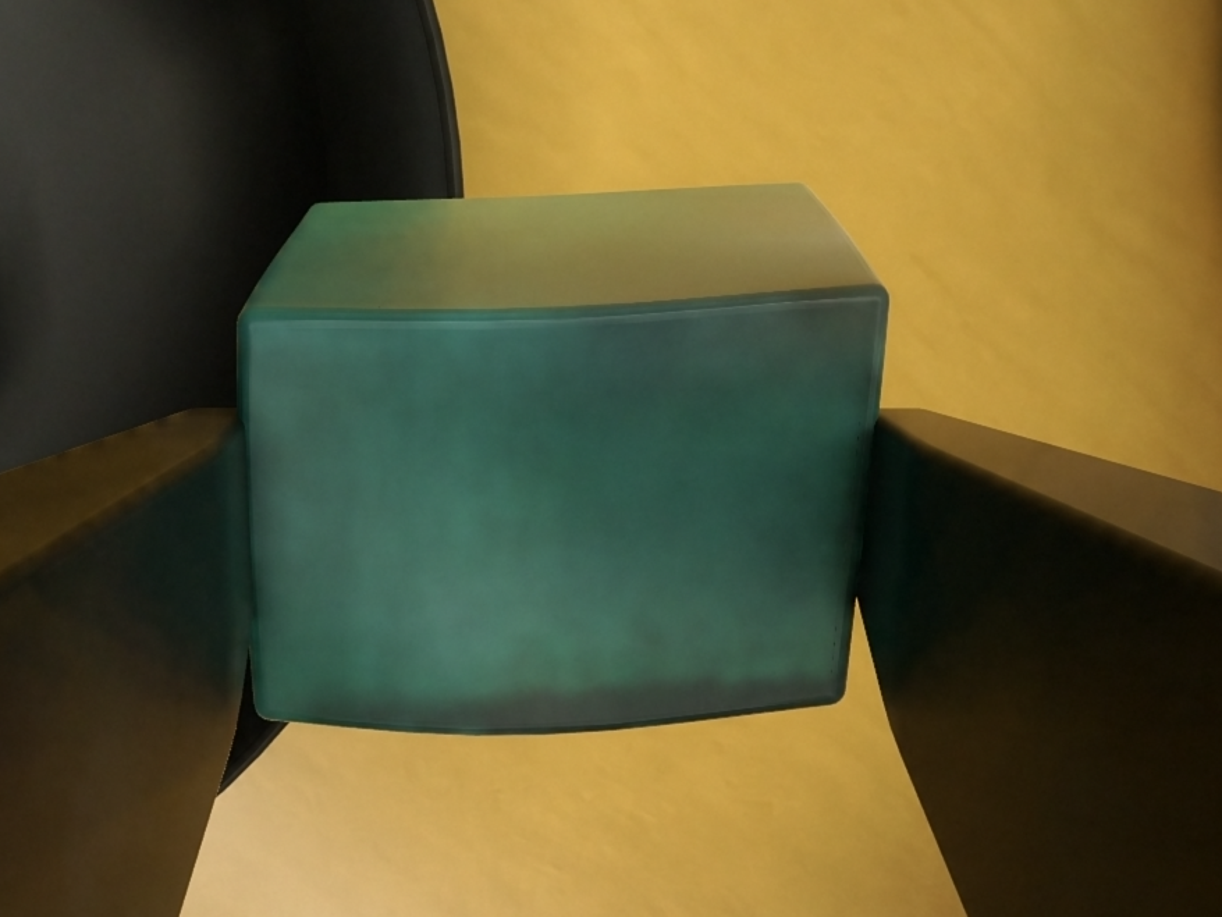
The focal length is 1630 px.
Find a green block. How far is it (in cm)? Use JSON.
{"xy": [565, 398], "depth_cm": 9.9}
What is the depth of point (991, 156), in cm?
23.5
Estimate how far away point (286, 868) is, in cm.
25.6
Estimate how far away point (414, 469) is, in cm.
10.1
